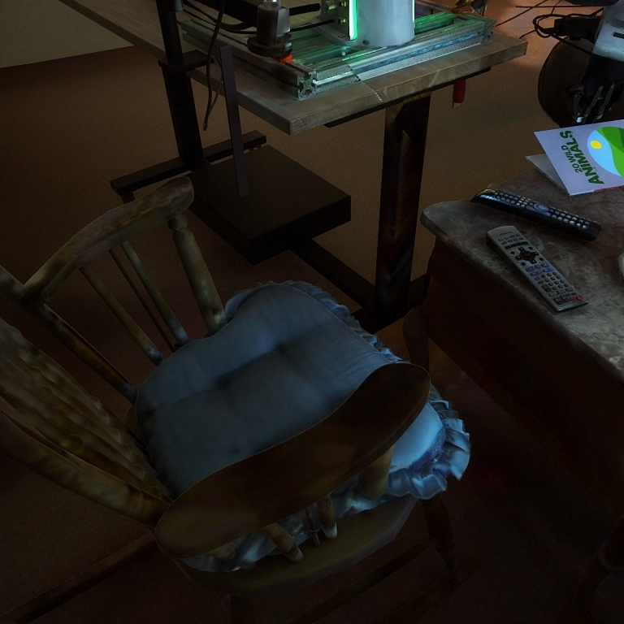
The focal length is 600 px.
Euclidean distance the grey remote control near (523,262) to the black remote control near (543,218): 122 millimetres
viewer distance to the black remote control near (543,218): 972 millimetres
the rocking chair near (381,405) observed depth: 565 millimetres
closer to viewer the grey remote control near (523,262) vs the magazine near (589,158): The grey remote control
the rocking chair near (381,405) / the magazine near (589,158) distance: 806 millimetres
